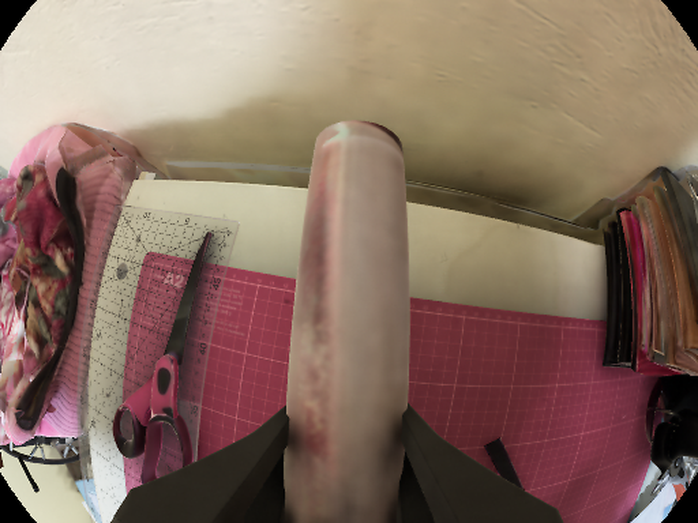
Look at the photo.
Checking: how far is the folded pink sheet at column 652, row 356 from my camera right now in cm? roughly 11.5 cm
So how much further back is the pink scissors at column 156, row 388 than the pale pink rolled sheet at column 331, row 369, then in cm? roughly 7.8 cm
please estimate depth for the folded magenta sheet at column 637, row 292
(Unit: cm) roughly 14.5 cm
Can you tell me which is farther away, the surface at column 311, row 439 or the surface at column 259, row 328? the surface at column 259, row 328
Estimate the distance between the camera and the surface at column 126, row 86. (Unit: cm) roughly 15.7 cm
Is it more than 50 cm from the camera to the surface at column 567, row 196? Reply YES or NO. NO
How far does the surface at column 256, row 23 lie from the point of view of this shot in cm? roughly 11.8 cm
